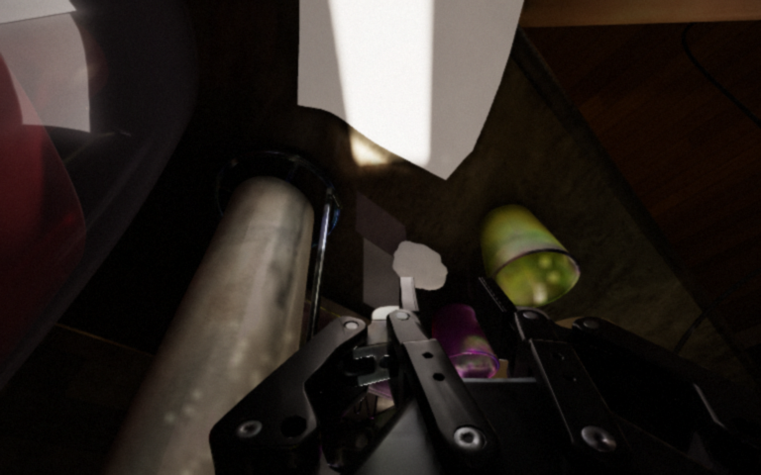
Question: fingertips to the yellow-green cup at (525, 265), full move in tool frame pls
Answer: right by 125 mm, then down by 56 mm, then forward by 192 mm

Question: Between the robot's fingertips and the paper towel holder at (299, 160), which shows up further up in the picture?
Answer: the paper towel holder at (299, 160)

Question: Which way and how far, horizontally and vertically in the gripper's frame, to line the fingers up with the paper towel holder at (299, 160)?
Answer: left by 106 mm, then up by 57 mm

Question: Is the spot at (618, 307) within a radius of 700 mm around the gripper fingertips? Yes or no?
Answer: yes

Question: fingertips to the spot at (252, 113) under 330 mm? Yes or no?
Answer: yes

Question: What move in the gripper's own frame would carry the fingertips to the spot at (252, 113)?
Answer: left by 143 mm, then up by 97 mm, then forward by 155 mm

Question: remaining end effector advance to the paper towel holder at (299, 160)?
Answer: 164 mm

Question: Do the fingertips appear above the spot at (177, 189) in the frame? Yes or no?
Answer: no

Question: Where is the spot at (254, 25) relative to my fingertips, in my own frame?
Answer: left by 125 mm, then up by 157 mm, then forward by 129 mm

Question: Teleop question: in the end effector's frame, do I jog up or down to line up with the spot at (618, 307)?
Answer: down

